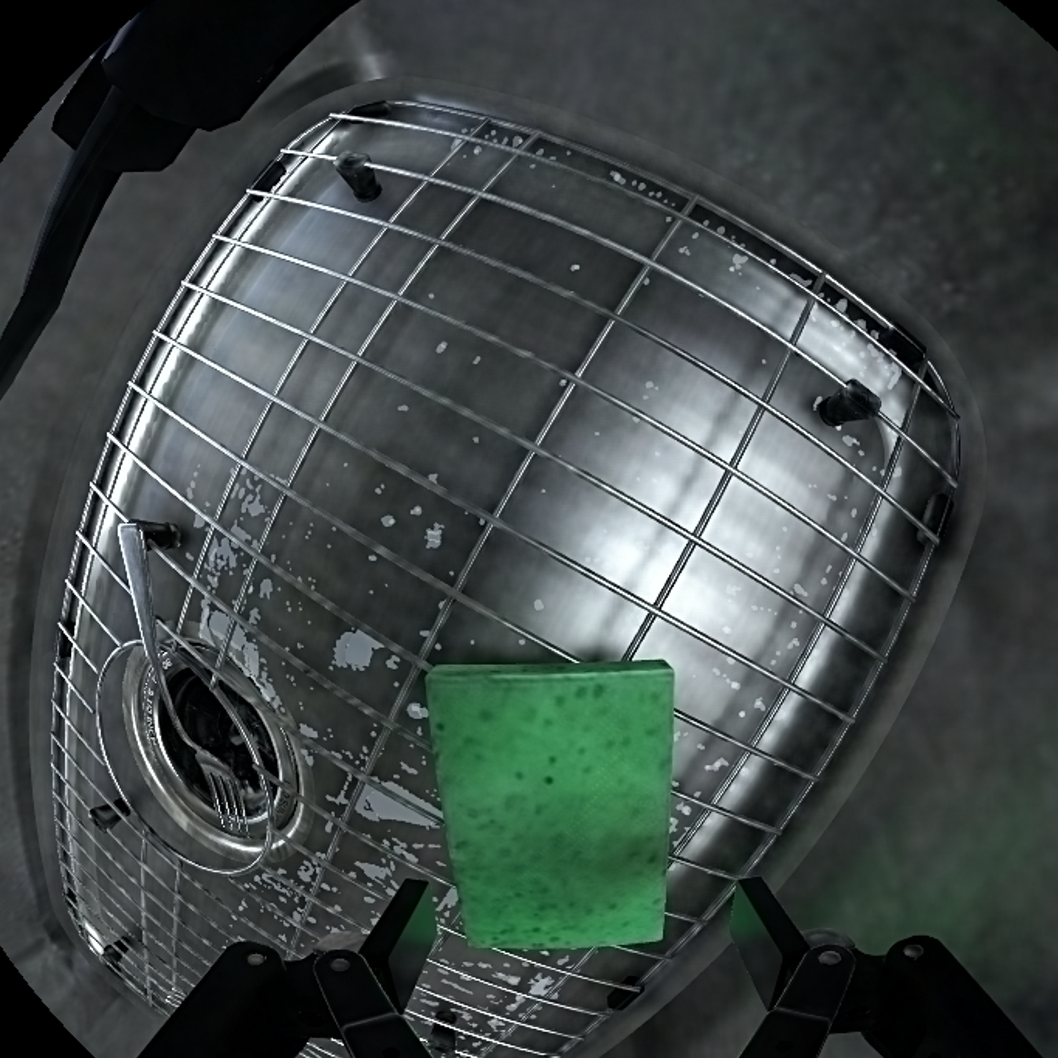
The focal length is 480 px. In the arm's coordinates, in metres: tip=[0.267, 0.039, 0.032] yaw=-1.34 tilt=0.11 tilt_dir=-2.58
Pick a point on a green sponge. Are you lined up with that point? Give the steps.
Green sponge: pixel (569, 812)
Spot straight below the gripper: (580, 850)
Gap right in the picture ≈ -0.003 m
Gap up in the picture ≈ 0.016 m
Picture right, in the arm's axes = (cos(yaw), sin(yaw)) = (cos(-1.34), sin(-1.34)) = (0.229, -0.973)
Picture up, in the arm's axes = (-sin(yaw), cos(yaw)) = (0.973, 0.229)
Move = gap right × picture right + gap up × picture up = -0.003 × (0.229, -0.973) + 0.016 × (0.973, 0.229) = (0.015, 0.007) m
Goal = tip + move = (0.267, 0.039) + (0.015, 0.007) = (0.282, 0.046) m
Distance to move = √(0.015² + 0.007²) = 0.017 m
Lined up (within 0.02 m)? 0.017 < 0.02, so yes
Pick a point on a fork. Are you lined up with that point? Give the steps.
Fork: pixel (138, 590)
Spot straight below the gripper: (580, 850)
Gap right in the picture ≈ -0.183 m
Gap up in the picture ≈ 0.083 m
Picture right, in the arm's axes = (cos(yaw), sin(yaw)) = (cos(-1.34), sin(-1.34)) = (0.229, -0.973)
Picture up, in the arm's axes = (-sin(yaw), cos(yaw)) = (0.973, 0.229)
Move = gap right × picture right + gap up × picture up = -0.183 × (0.229, -0.973) + 0.083 × (0.973, 0.229) = (0.039, 0.197) m
Goal = tip + move = (0.267, 0.039) + (0.039, 0.197) = (0.306, 0.236) m
Distance to move = √(0.039² + 0.197²) = 0.201 m
Lined up (within 0.02 m)? 0.201 ≥ 0.02, so no
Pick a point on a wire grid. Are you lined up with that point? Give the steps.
Wire grid: pixel (67, 643)
Spot straight below the gripper: (580, 850)
Gap right in the picture ≈ -0.279 m
Gap up in the picture ≈ 0.049 m
Picture right, in the arm's axes = (cos(yaw), sin(yaw)) = (cos(-1.34), sin(-1.34)) = (0.229, -0.973)
Picture up, in the arm's axes = (-sin(yaw), cos(yaw)) = (0.973, 0.229)
Move = gap right × picture right + gap up × picture up = -0.279 × (0.229, -0.973) + 0.049 × (0.973, 0.229) = (-0.016, 0.283) m
Goal = tip + move = (0.267, 0.039) + (-0.016, 0.283) = (0.251, 0.322) m
Distance to move = √((-0.016)² + 0.283²) = 0.283 m
Lined up (within 0.02 m)? 0.283 ≥ 0.02, so no
